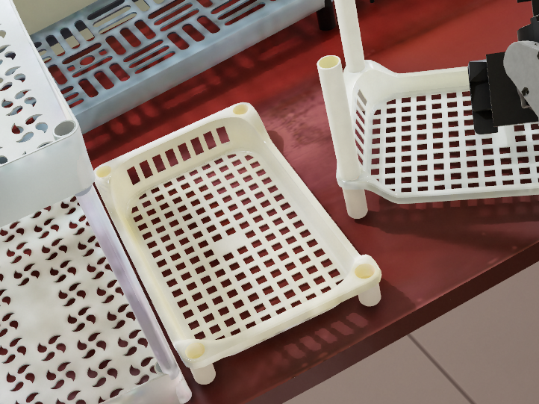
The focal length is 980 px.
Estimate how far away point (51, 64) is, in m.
1.200
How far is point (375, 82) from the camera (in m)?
1.021
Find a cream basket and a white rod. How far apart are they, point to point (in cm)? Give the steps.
Cream basket: pixel (342, 256), depth ≈ 90.2 cm
White rod: pixel (346, 145), depth ≈ 87.2 cm
Gap in the image plane ≈ 10.1 cm
Depth gap = 90.2 − 87.2 = 3.0 cm
Distance = √(gap in the image plane² + depth gap²) = √(10.1² + 3.0²) = 10.5 cm
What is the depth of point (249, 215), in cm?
98.2
